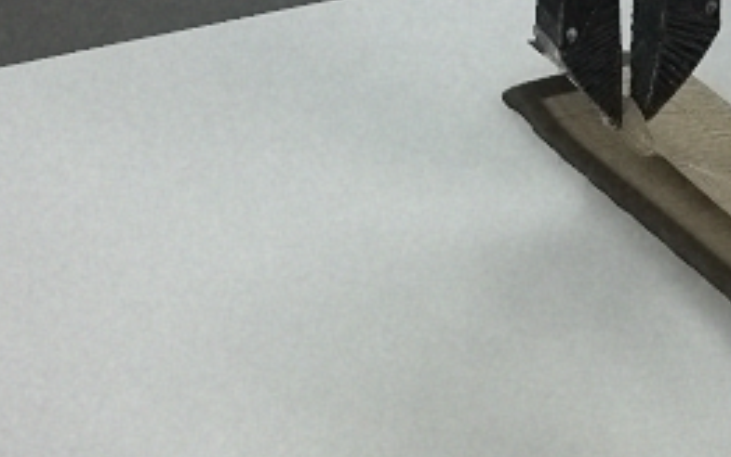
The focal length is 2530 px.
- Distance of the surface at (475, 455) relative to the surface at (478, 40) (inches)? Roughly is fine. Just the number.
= 14
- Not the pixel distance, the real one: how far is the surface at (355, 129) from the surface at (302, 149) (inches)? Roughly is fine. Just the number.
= 1
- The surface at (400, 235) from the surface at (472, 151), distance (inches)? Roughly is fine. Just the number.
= 3
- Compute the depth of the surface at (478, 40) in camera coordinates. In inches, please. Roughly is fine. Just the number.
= 47
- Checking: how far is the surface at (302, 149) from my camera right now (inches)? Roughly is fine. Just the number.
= 43
